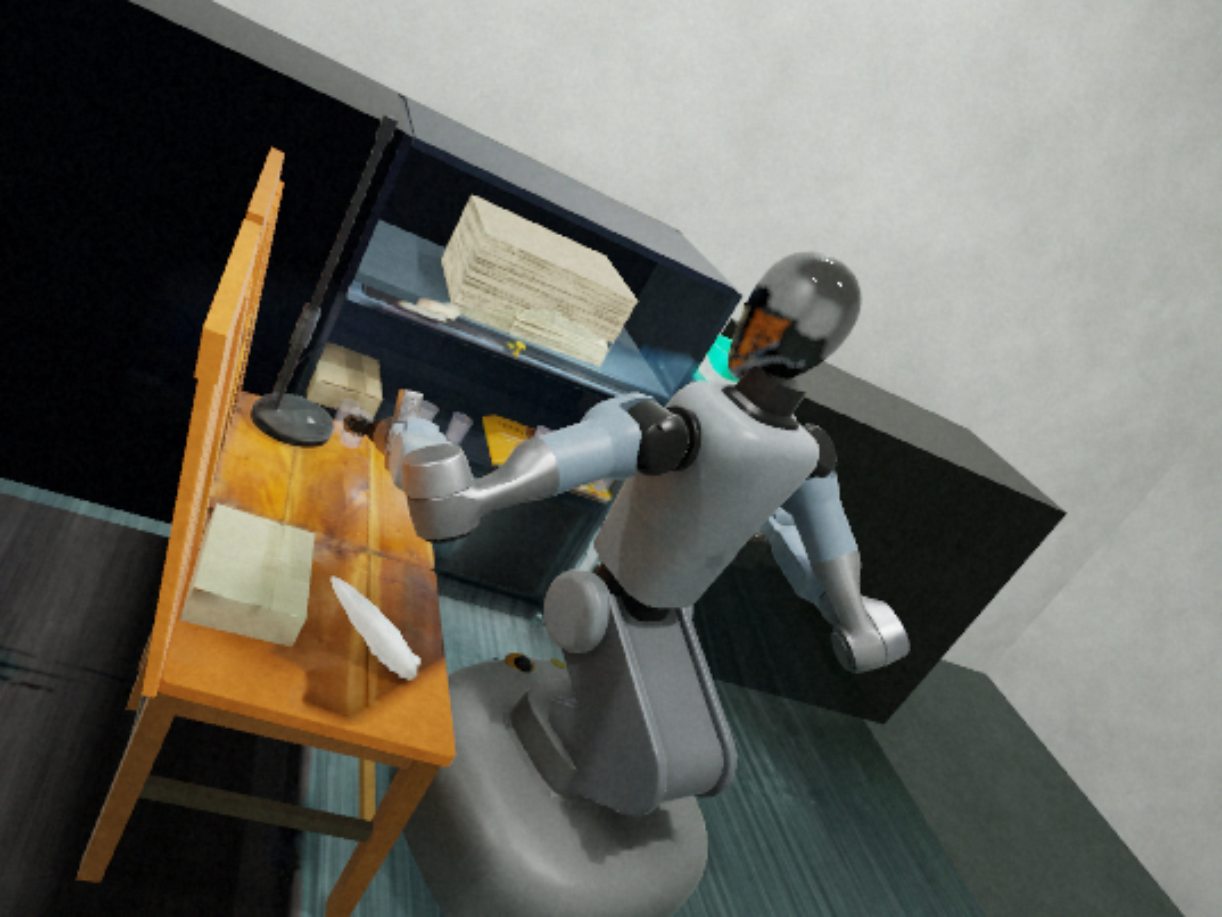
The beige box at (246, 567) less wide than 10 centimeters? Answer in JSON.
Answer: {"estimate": false}
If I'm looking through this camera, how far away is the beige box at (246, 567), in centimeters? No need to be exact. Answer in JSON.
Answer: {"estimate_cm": 133}
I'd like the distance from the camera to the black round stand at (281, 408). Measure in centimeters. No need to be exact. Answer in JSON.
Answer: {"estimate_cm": 184}
